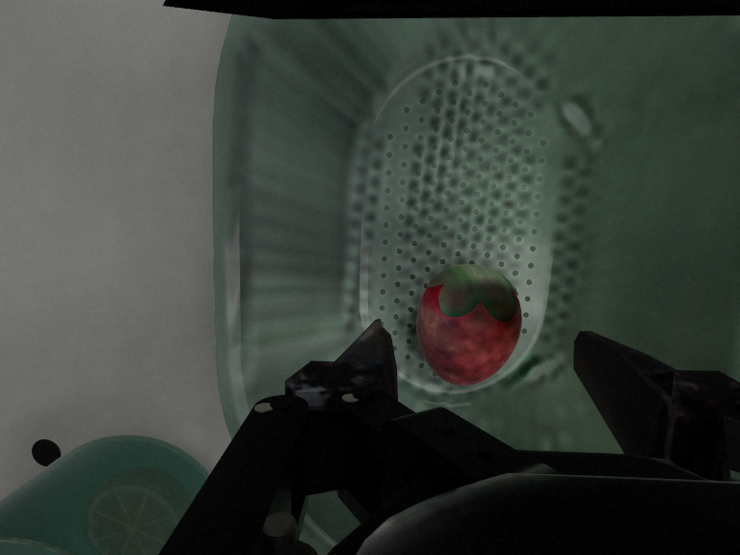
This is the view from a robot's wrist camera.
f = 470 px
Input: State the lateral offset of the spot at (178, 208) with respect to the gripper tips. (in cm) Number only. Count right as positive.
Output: -14.7
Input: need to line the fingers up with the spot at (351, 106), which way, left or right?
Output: left
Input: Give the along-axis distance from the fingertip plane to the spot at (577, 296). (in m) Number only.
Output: 0.042
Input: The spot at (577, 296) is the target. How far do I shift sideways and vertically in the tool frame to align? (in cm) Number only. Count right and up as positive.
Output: +6.0, +1.1
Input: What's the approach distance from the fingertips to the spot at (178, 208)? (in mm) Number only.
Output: 55
